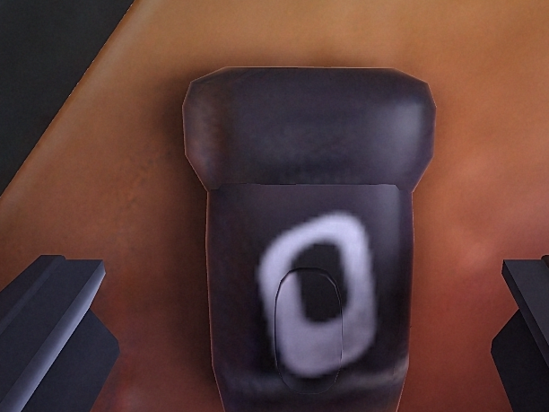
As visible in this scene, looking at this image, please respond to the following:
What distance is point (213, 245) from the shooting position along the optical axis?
13.5 centimetres

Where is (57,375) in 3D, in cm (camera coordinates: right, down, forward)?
(-3.7, 2.9, 10.8)

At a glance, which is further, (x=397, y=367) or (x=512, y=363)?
(x=397, y=367)

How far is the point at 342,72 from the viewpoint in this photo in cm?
12.4

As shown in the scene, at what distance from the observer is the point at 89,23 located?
2.663 feet

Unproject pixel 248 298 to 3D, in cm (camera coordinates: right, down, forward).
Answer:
(-0.5, 2.0, 13.4)

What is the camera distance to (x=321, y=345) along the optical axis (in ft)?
0.435

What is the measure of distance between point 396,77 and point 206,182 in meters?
0.045

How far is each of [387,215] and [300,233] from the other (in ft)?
0.062

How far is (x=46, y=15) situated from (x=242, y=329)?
779mm

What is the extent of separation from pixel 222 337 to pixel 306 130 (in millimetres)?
51

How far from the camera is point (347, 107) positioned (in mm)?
122

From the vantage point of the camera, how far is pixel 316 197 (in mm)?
127

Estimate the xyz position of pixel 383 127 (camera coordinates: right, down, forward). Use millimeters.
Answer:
(22, -16, 123)

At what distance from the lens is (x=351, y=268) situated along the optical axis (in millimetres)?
130

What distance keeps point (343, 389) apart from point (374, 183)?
1.87 inches

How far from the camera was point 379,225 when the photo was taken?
12.8cm

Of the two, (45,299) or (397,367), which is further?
(397,367)

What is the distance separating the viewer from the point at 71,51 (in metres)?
0.822

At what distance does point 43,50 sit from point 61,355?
790 mm
